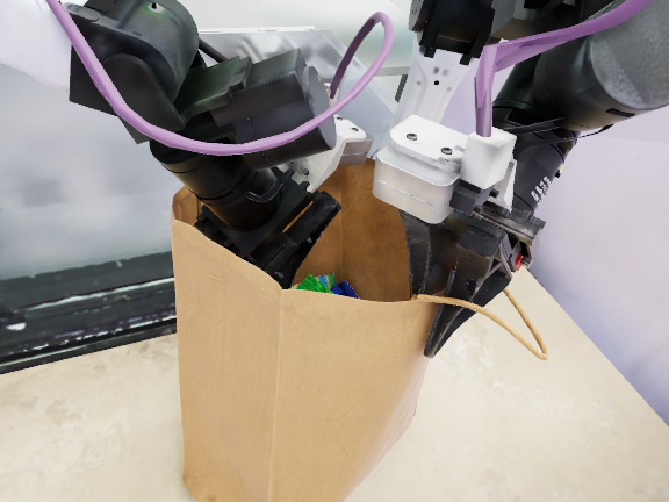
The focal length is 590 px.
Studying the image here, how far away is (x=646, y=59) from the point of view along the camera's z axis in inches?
11.40

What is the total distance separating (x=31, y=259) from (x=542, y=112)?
25.43 inches

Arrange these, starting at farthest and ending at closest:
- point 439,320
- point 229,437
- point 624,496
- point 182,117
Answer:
1. point 624,496
2. point 229,437
3. point 439,320
4. point 182,117

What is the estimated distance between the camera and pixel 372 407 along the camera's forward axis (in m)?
0.439

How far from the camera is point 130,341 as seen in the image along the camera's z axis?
704 mm

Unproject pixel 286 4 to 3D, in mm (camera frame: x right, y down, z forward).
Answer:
(-130, -664, 1570)

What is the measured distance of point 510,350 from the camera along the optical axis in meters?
0.826

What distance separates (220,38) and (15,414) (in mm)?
923

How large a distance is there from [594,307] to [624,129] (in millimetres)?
268

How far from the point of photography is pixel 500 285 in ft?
1.360

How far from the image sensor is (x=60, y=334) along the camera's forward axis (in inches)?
26.50

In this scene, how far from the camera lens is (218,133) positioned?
0.378 m

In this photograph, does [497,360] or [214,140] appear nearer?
[214,140]

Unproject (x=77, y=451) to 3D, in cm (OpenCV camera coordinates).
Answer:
(-26.5, 20.7, 58.7)

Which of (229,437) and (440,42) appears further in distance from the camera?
(440,42)

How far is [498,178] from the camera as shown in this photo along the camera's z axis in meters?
0.285

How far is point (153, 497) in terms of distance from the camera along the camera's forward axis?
1.882ft

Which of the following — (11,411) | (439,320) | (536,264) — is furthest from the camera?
(536,264)

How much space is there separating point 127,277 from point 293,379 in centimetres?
41.7

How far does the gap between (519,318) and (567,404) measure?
0.140 m

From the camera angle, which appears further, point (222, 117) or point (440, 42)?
point (440, 42)

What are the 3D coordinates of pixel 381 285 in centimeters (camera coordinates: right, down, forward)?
(4.9, 3.6, 62.3)

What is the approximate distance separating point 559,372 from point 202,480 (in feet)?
1.651
